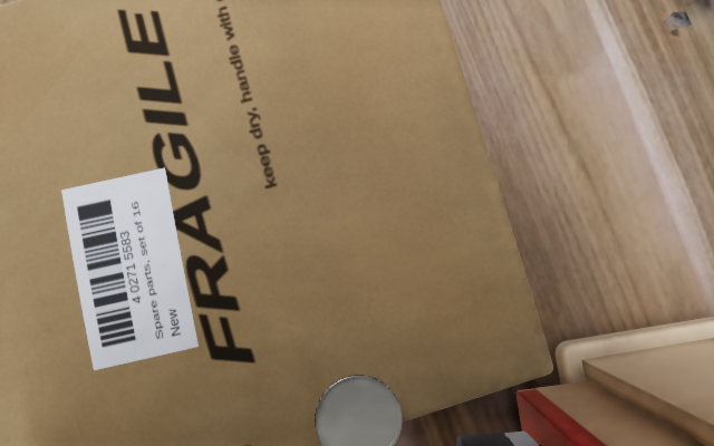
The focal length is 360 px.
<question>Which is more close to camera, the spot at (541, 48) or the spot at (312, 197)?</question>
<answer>the spot at (312, 197)</answer>
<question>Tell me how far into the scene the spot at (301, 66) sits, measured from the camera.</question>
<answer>0.105 metres</answer>
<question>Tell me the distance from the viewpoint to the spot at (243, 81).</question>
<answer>0.105 metres</answer>
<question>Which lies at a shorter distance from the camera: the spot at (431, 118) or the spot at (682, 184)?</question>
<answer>the spot at (431, 118)</answer>
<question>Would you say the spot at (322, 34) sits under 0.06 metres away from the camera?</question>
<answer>no</answer>
